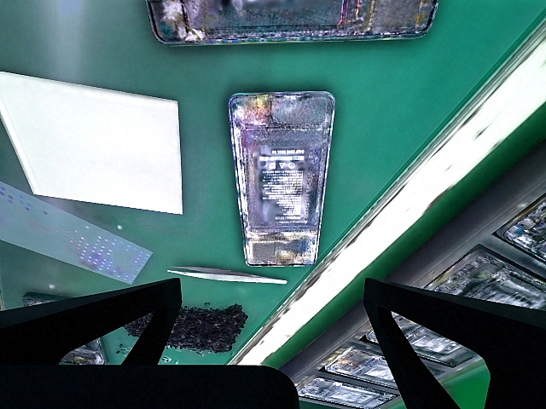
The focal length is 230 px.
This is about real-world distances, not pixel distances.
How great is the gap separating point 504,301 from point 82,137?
43.9 cm

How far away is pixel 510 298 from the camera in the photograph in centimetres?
24.8

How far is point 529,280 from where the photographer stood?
0.780 ft

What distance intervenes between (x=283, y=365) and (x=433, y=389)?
0.384m

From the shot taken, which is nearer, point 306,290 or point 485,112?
point 485,112

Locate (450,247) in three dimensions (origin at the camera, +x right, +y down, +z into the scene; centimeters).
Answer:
(17.2, 4.2, 21.8)

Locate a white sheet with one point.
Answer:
(77,135)

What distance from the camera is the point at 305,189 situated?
189 mm

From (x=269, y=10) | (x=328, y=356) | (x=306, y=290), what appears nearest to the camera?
(x=269, y=10)

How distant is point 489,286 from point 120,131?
0.381m

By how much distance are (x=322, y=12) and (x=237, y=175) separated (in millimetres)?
117

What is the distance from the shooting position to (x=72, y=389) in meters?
0.029

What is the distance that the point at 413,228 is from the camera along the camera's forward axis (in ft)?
0.780

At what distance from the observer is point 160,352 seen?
91 mm

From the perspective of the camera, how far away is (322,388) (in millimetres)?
376

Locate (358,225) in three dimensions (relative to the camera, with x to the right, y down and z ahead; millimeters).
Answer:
(84, 20, 222)

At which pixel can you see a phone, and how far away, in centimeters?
(295, 129), 16.3 centimeters

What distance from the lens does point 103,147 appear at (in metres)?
0.176

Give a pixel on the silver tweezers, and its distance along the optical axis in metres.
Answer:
(241, 277), 0.247 metres

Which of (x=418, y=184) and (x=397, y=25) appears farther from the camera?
(x=418, y=184)
